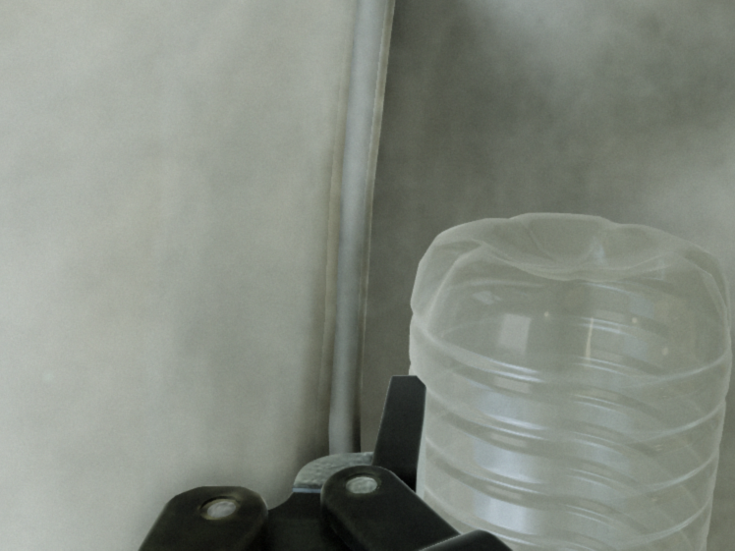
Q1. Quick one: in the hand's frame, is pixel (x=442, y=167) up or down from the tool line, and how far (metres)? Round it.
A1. up by 0.04

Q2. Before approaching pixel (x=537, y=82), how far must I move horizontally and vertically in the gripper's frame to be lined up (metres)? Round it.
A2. left by 0.02; up by 0.07

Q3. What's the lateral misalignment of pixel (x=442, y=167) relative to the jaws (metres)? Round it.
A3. left by 0.04

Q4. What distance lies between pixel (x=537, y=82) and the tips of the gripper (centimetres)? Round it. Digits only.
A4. 7

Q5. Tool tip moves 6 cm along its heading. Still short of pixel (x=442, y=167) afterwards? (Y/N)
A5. N

